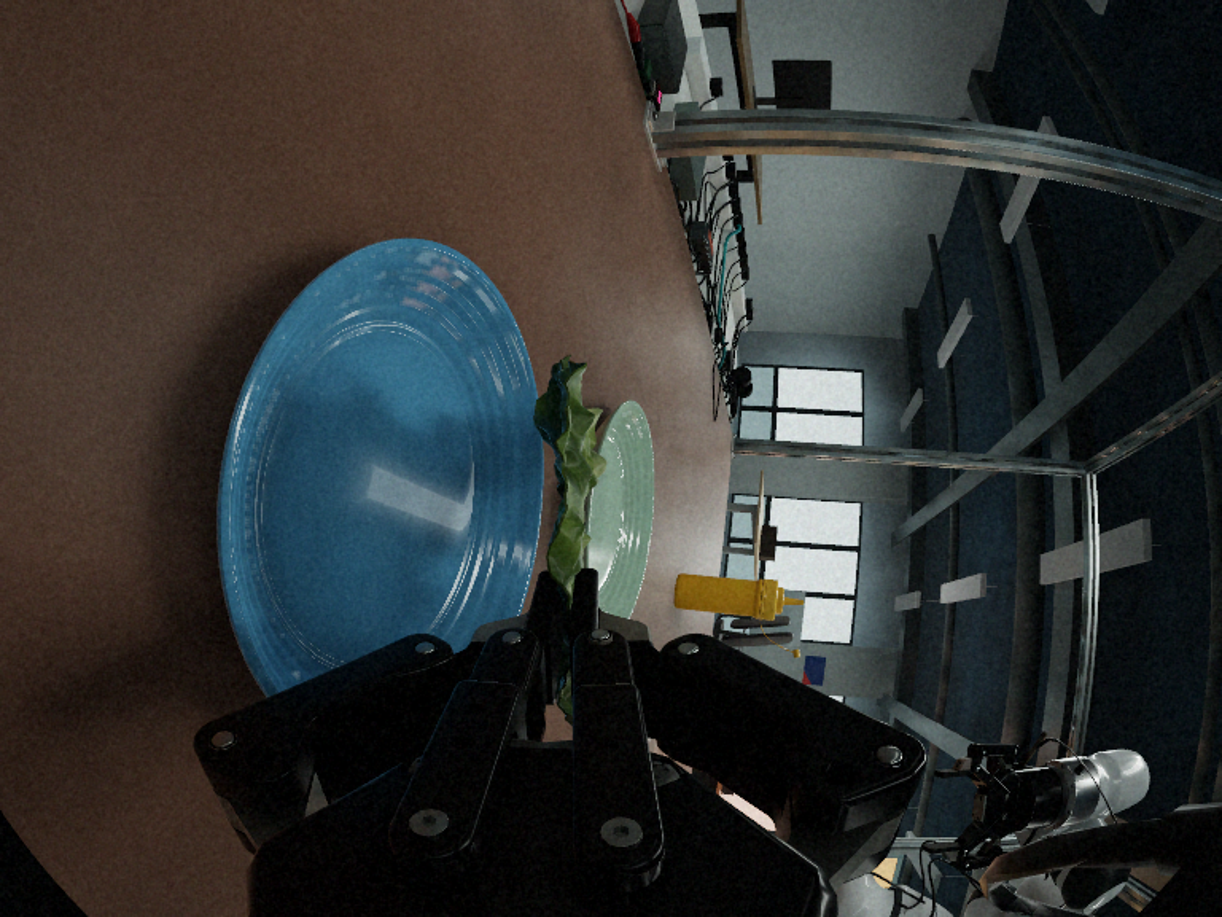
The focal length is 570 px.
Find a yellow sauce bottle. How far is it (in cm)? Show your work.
Position in the image: (697, 591)
Endpoints: (674, 589), (760, 599)
Apparent size = √((760 − 674)² + (599 − 589)²) = 87 px
True size ≈ 13.6 cm
Distance = focal length × true size ÷ apparent size = 570 × 13.6 ÷ 87 = 89.1 cm
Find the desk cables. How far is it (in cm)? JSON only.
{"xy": [732, 185], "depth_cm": 113.7}
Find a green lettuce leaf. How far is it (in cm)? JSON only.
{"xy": [575, 432], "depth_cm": 15.2}
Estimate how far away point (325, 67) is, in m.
0.153
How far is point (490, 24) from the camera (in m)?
0.248
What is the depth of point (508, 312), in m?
0.251
